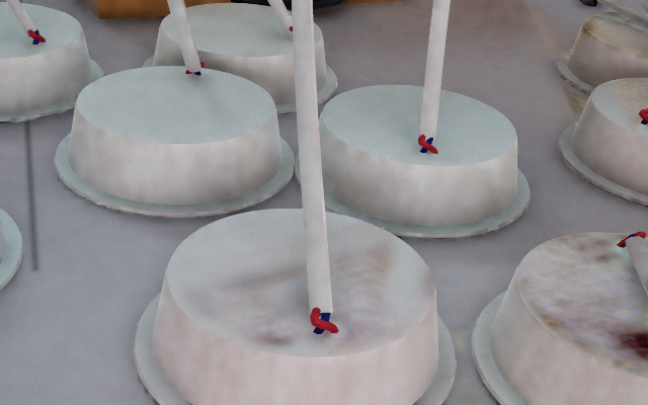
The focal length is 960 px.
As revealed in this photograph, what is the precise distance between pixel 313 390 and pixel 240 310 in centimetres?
2.3

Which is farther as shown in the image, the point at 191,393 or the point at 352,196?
the point at 352,196

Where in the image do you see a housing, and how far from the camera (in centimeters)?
(309, 330), 19.5 centimeters

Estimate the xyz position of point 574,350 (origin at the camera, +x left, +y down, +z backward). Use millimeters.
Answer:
(-51, 30, -197)

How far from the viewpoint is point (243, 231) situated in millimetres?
227

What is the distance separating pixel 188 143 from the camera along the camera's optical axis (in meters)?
0.27

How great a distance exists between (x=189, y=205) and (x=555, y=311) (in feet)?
0.36

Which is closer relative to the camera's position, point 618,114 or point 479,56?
point 618,114

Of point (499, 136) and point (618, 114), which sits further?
point (618, 114)

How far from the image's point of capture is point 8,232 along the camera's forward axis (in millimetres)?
252

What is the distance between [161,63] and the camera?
0.34m

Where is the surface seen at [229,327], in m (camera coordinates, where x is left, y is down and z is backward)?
(0.019, 0.025, -0.193)

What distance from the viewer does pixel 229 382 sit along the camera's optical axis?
19.2cm

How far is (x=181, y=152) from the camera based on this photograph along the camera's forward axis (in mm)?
266

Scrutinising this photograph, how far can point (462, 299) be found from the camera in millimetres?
245

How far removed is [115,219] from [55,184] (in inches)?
1.06

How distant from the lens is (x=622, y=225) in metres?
0.29

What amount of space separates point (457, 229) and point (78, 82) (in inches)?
5.71
